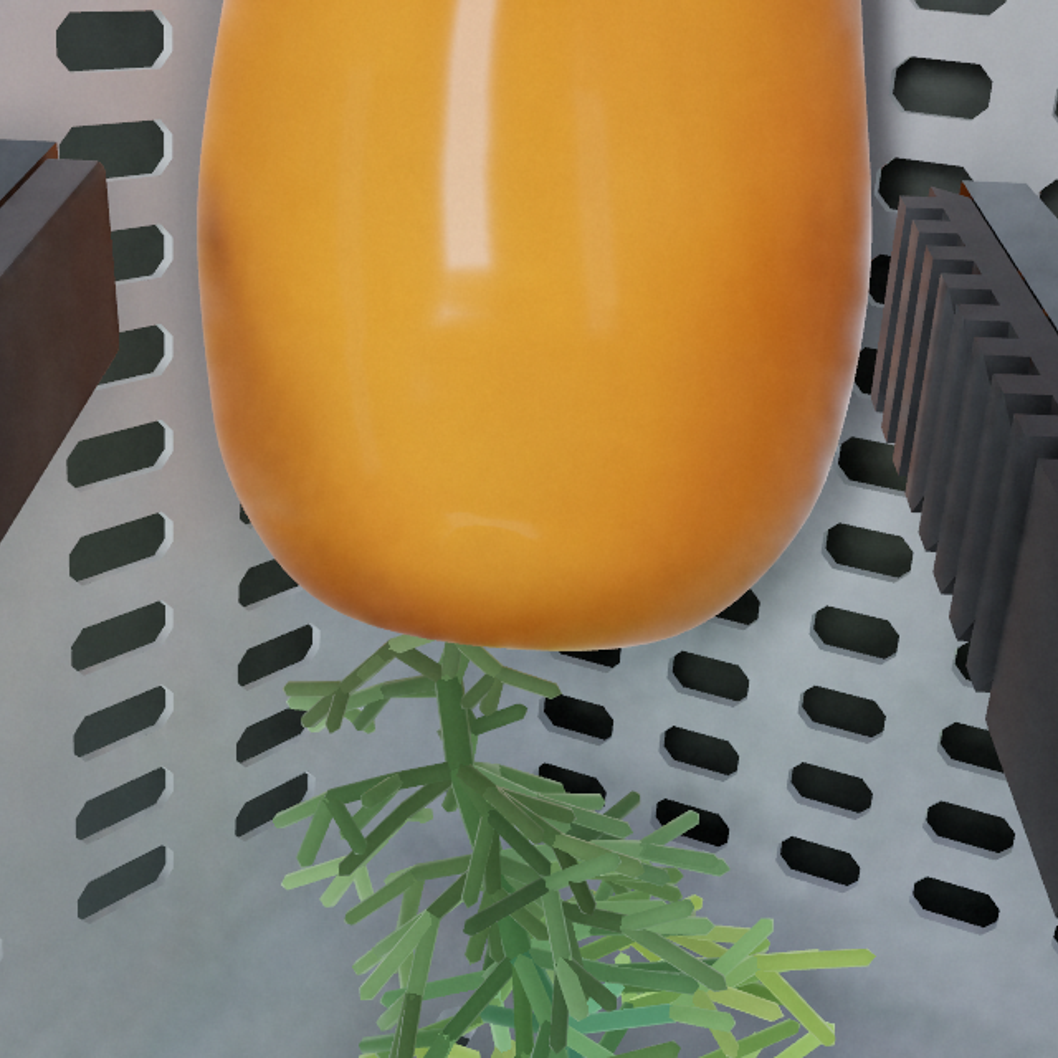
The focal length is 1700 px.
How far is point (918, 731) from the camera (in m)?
0.139
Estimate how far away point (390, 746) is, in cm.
15.9
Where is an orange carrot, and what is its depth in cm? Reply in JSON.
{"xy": [557, 311], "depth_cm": 9.8}
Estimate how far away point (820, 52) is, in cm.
10.2
